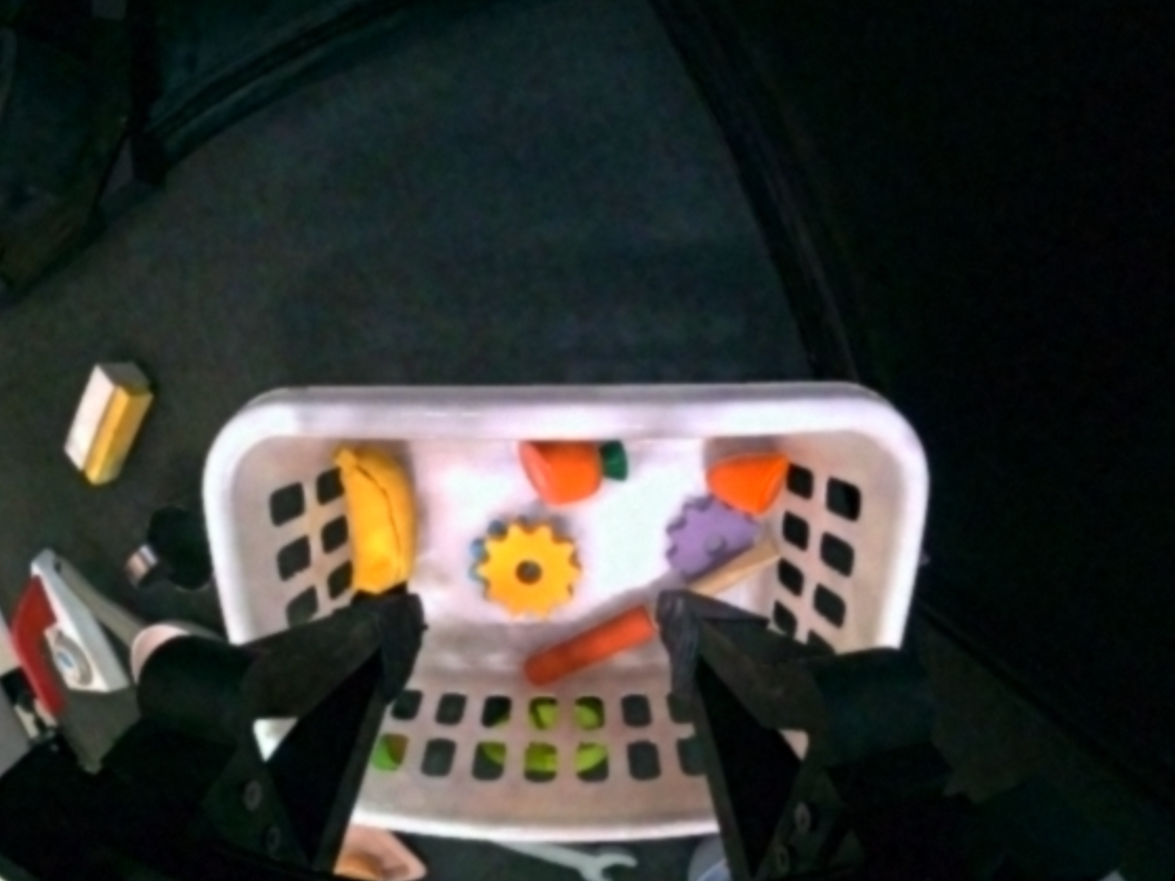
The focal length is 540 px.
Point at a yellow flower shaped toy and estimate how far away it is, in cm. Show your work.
Location: (496, 567)
Opposite edges: (486, 537), (572, 597)
Apparent size = sqrt((572 - 486)^2 + (597 - 537)^2) = 105 px
Physical size: about 5.3 cm
Distance from the camera = focal length * physical size / apparent size = 540 * 5.3 / 105 = 27.3 cm
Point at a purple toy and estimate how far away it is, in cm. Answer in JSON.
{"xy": [729, 525], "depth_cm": 26.8}
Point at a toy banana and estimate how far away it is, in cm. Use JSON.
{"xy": [374, 506], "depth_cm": 24.5}
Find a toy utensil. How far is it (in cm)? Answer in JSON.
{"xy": [567, 663], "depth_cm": 26.5}
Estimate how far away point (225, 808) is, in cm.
4.9
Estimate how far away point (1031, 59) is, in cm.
8.7
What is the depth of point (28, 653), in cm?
23.3
